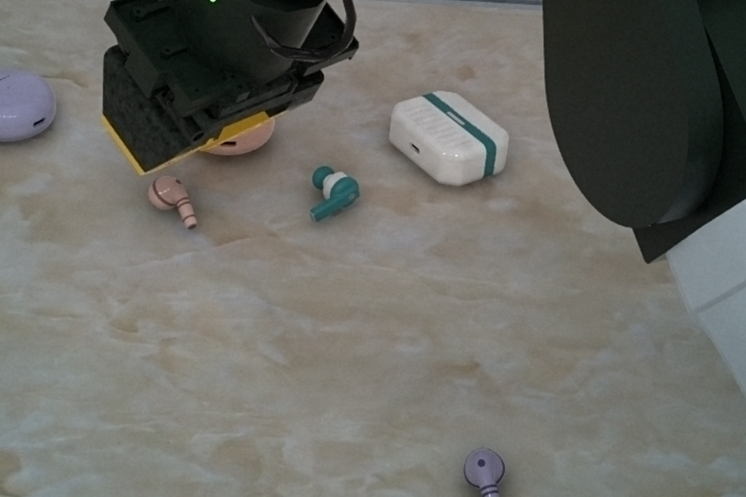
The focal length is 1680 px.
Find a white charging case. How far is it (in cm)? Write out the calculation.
Location: (432, 140)
Edges: (400, 101), (494, 173)
Apparent span = √((494 - 400)² + (173 - 101)²) = 118 px
Real span ≈ 6.4 cm
Distance = focal length × real span / apparent span = 1680 × 6.4 / 118 = 91.1 cm
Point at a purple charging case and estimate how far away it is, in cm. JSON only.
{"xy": [17, 91], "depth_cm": 88.1}
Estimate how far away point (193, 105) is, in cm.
71.4
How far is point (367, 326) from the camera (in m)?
0.77
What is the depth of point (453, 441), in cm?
70.9
